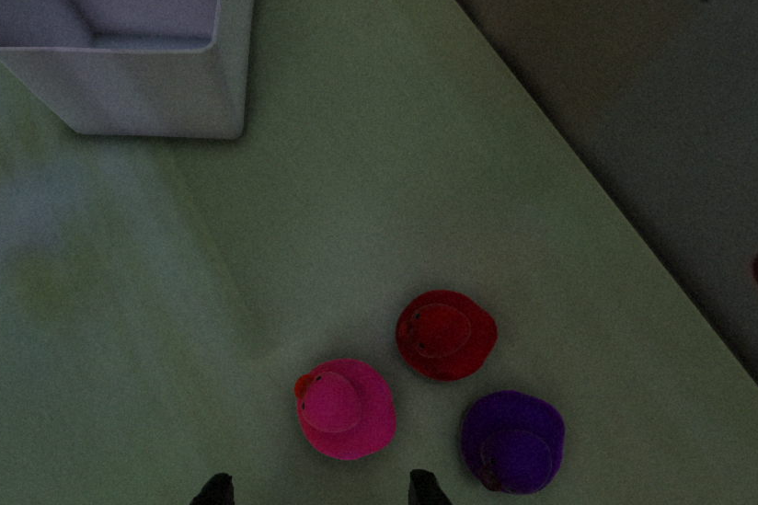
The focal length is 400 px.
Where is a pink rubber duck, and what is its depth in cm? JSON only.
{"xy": [333, 391], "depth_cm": 17.5}
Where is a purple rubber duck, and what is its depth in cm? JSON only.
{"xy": [526, 448], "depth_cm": 17.2}
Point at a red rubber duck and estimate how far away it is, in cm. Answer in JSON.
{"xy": [452, 338], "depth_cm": 18.1}
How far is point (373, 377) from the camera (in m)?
0.205
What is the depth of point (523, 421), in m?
0.196
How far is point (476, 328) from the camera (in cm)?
20.5
